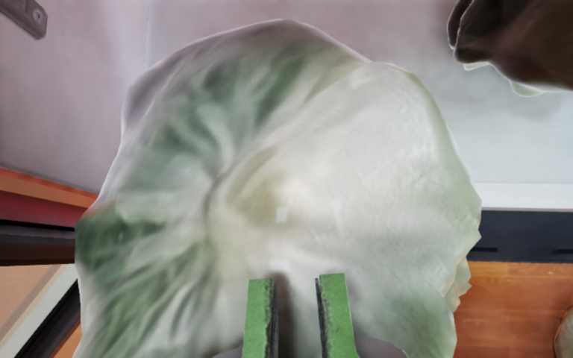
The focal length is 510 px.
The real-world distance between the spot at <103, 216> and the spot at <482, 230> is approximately 351mm.
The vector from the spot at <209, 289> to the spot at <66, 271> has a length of 306mm.
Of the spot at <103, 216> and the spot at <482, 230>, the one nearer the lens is the spot at <103, 216>.
